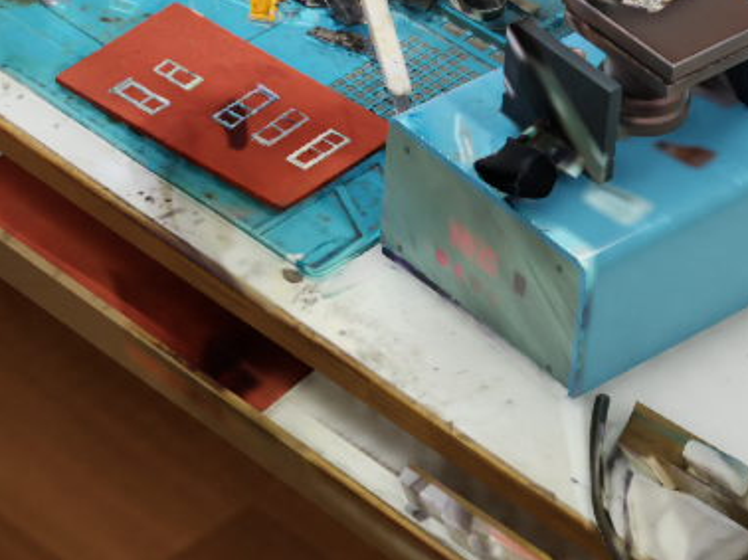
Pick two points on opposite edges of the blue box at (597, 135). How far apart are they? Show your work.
Physical size ~ 19.0 cm
Edges: (540, 26), (701, 332)
Size in the image = sqrt((701 - 540)**2 + (332 - 26)**2) = 346 px
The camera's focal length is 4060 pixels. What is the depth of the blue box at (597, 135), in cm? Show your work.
Depth = focal length * physical size / size in the image = 4060 * 19.0 / 346 = 222.9 cm
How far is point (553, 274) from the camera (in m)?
2.104
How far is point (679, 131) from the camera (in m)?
2.174
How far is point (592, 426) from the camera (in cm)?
210.6
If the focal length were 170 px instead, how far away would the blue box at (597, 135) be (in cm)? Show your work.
Depth = focal length * physical size / size in the image = 170 * 19.0 / 346 = 9.3 cm
